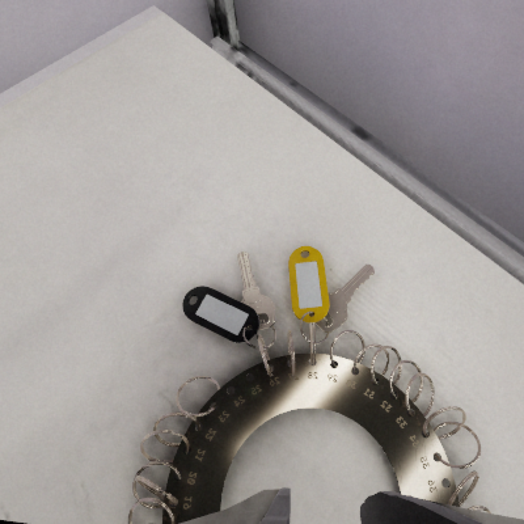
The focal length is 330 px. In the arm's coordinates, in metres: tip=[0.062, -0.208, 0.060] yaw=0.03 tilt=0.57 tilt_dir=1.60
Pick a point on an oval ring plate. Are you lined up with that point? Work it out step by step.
Oval ring plate: at (199, 473)
Spot straight below the gripper: (306, 432)
Error right in the picture ≈ -0.053 m
Error up in the picture ≈ -0.016 m
Picture right, in the arm's axes = (cos(yaw), sin(yaw)) = (cos(0.03), sin(0.03)) = (1.000, 0.030)
Picture up, in the arm's axes = (-sin(yaw), cos(yaw)) = (-0.030, 1.000)
Move = error right · picture right + error up · picture up = -0.053 · (1.000, 0.030) + (-0.016) · (-0.030, 1.000) = (-0.053, -0.018) m
New position = tip + move = (0.062, -0.208) + (-0.053, -0.018) = (0.009, -0.226) m
Distance to move = √((-0.053)² + (-0.018)²) = 0.056 m
Lined up (within 0.02 m)? 0.056 ≥ 0.02, so no
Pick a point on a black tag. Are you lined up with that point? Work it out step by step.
Black tag: at (220, 321)
Spot straight below the gripper: (306, 432)
Error right in the picture ≈ -0.048 m
Error up in the picture ≈ 0.057 m
Picture right, in the arm's axes = (cos(yaw), sin(yaw)) = (cos(0.03), sin(0.03)) = (1.000, 0.030)
Picture up, in the arm's axes = (-sin(yaw), cos(yaw)) = (-0.030, 1.000)
Move = error right · picture right + error up · picture up = -0.048 · (1.000, 0.030) + 0.057 · (-0.030, 1.000) = (-0.050, 0.056) m
New position = tip + move = (0.062, -0.208) + (-0.050, 0.056) = (0.012, -0.152) m
Distance to move = √((-0.050)² + 0.056²) = 0.075 m
Lined up (within 0.02 m)? 0.075 ≥ 0.02, so no
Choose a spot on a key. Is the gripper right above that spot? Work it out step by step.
Key: at (337, 300)
Spot straight below the gripper: (306, 432)
Error right in the picture ≈ 0.019 m
Error up in the picture ≈ 0.070 m
Picture right, in the arm's axes = (cos(yaw), sin(yaw)) = (cos(0.03), sin(0.03)) = (1.000, 0.030)
Picture up, in the arm's axes = (-sin(yaw), cos(yaw)) = (-0.030, 1.000)
Move = error right · picture right + error up · picture up = 0.019 · (1.000, 0.030) + 0.070 · (-0.030, 1.000) = (0.017, 0.071) m
New position = tip + move = (0.062, -0.208) + (0.017, 0.071) = (0.079, -0.137) m
Distance to move = √(0.017² + 0.071²) = 0.073 m
Lined up (within 0.02 m)? 0.073 ≥ 0.02, so no
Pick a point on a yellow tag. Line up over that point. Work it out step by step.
Yellow tag: at (305, 286)
Spot straight below the gripper: (306, 432)
Error right in the picture ≈ 0.000 m
Error up in the picture ≈ 0.079 m
Picture right, in the arm's axes = (cos(yaw), sin(yaw)) = (cos(0.03), sin(0.03)) = (1.000, 0.030)
Picture up, in the arm's axes = (-sin(yaw), cos(yaw)) = (-0.030, 1.000)
Move = error right · picture right + error up · picture up = 0.000 · (1.000, 0.030) + 0.079 · (-0.030, 1.000) = (-0.002, 0.079) m
New position = tip + move = (0.062, -0.208) + (-0.002, 0.079) = (0.060, -0.129) m
Distance to move = √((-0.002)² + 0.079²) = 0.079 m
Lined up before moving (within 0.02 m)? 0.079 ≥ 0.02, so no
